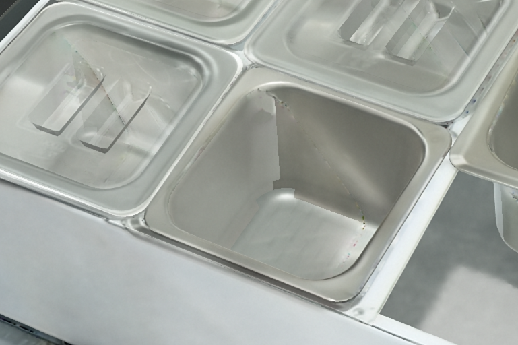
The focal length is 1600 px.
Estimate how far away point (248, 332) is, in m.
1.031
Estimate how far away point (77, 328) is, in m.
1.115
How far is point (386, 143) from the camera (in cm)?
112.2
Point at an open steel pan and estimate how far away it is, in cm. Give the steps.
Location: (252, 207)
Edges: (194, 139), (404, 221)
Apparent size = sqrt((404 - 194)^2 + (221 - 139)^2) = 225 px
Actual size: about 15.9 cm
Depth = focal length * actual size / apparent size = 1600 * 15.9 / 225 = 113.1 cm
